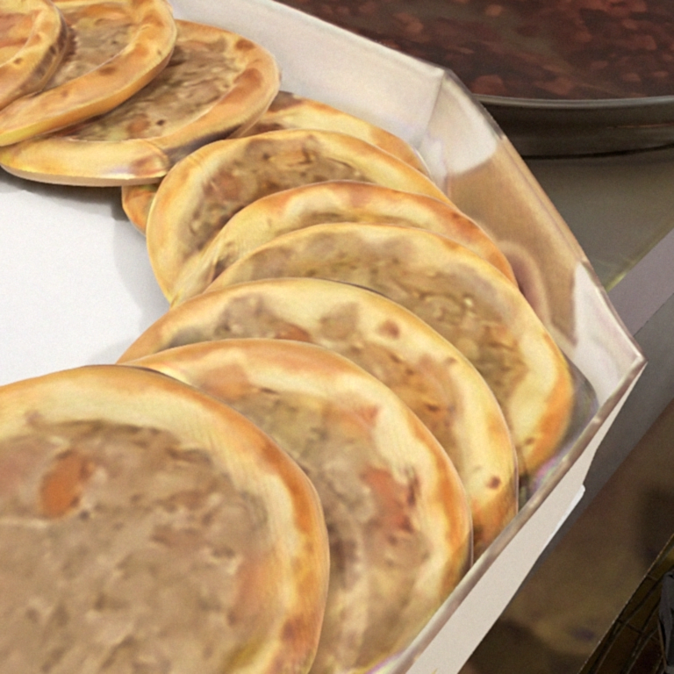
Say the depth of the spot at (125, 531). I need it in centimetres. Use a full sentence. -> Measured from the camera, the spot at (125, 531) is 29.9 centimeters away.
Say the depth of the spot at (276, 576). I need it in centimetres. Use a full sentence. -> Measured from the camera, the spot at (276, 576) is 29.3 centimeters away.
Say the depth of the spot at (353, 3). I need it in centimetres. Use a full sentence. -> Measured from the camera, the spot at (353, 3) is 60.6 centimeters away.
Say the depth of the spot at (41, 42). I need it in centimetres. Use a full sentence. -> Measured from the camera, the spot at (41, 42) is 45.9 centimeters away.
Say the depth of the spot at (302, 241). I need it in centimetres. Use a full sentence. -> Measured from the camera, the spot at (302, 241) is 39.6 centimeters away.
Say the depth of the spot at (613, 268). I need it in centimetres. Use a full sentence. -> Measured from the camera, the spot at (613, 268) is 49.6 centimeters away.
Roughly how far is the spot at (613, 268) from the spot at (344, 396) in the actual scene, in centimetres? Use a full sentence. -> The spot at (613, 268) and the spot at (344, 396) are 18.9 centimeters apart.
